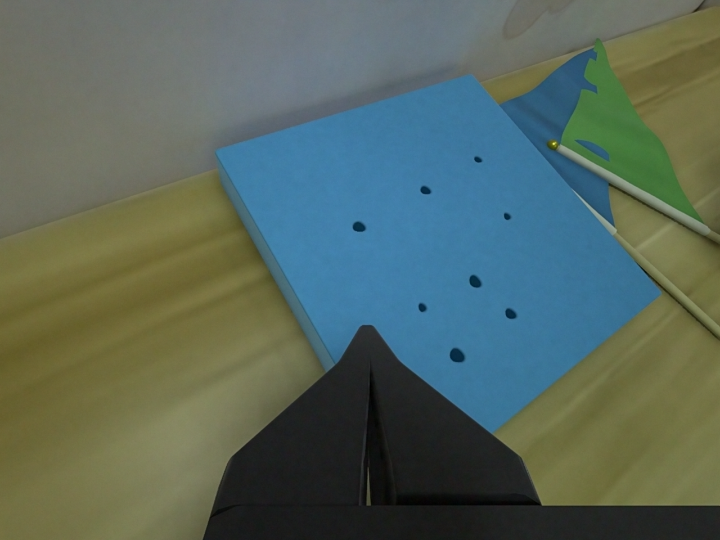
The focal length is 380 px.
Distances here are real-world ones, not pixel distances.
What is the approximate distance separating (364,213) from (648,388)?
0.203 m

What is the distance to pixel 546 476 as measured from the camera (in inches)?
7.75

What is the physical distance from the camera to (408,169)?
0.755 feet

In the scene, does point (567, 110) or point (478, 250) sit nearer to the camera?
point (478, 250)

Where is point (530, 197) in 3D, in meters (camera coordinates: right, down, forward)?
(0.108, -0.046, 0.241)

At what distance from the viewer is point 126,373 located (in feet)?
0.581

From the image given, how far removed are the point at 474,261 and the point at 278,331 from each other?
0.113 metres

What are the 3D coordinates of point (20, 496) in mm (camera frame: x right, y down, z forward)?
(-135, 90, 151)

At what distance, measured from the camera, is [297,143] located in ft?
0.724

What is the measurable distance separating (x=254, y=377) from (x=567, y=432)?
17.2 centimetres

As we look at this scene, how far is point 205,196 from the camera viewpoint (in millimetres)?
225

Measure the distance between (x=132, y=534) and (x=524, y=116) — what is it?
1.190 ft

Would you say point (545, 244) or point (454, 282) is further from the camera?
point (545, 244)

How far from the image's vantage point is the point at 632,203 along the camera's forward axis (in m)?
0.302

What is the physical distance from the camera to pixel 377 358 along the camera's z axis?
9.4 cm

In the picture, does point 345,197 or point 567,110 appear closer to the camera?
point 345,197

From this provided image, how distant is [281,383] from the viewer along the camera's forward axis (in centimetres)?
18.9
